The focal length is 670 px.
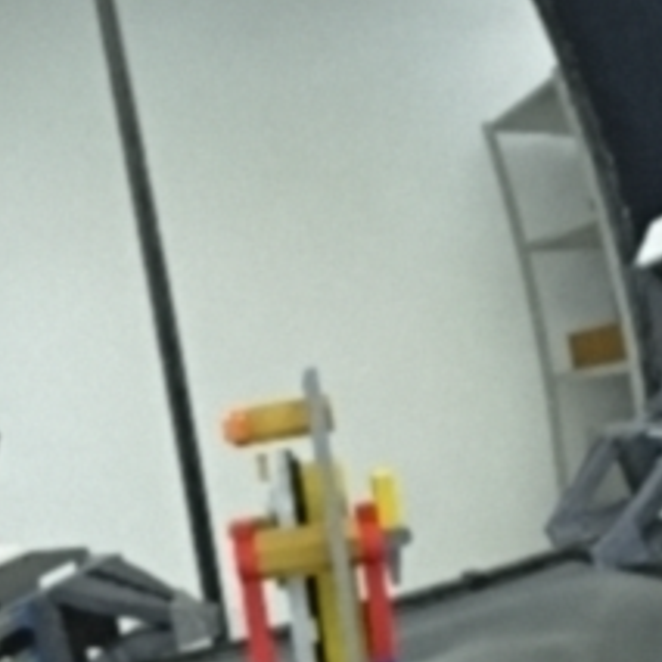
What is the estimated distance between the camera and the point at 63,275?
65.25 inches

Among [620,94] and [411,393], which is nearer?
[620,94]

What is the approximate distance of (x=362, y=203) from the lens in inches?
78.80

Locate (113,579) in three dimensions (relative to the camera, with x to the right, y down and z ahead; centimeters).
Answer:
(-10.2, 11.9, 29.4)

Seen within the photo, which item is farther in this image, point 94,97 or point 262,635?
point 94,97

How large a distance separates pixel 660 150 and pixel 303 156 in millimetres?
1304

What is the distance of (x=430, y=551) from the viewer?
1.892 meters

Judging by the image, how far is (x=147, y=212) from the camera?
2.048ft

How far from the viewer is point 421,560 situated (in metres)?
1.876

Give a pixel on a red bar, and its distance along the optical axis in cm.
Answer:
(250, 579), 25.9 cm

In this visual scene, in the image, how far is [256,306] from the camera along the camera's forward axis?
71.91 inches

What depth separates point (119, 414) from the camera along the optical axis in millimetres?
1645

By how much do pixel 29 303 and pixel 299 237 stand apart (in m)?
0.765

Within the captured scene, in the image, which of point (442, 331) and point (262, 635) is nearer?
point (262, 635)

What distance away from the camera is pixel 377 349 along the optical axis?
1.933m

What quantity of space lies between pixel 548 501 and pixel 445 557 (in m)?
0.419

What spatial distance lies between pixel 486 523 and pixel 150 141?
58.31 inches

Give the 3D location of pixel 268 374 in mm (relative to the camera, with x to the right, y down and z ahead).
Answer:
(-167, 117, 1805)
